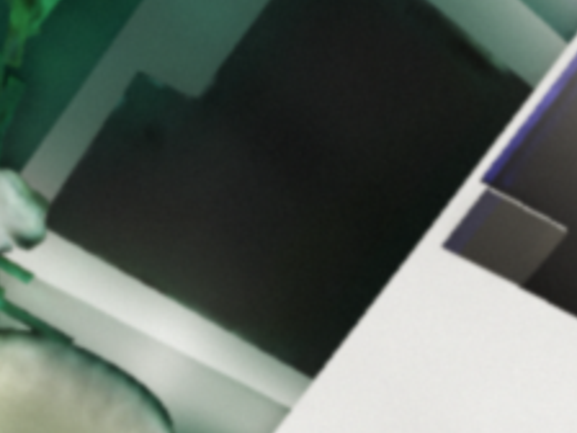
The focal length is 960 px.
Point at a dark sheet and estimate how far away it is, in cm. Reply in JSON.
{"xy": [351, 3], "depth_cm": 19.7}
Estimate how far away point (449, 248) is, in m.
0.235
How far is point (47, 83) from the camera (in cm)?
20.6
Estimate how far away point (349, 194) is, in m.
0.226
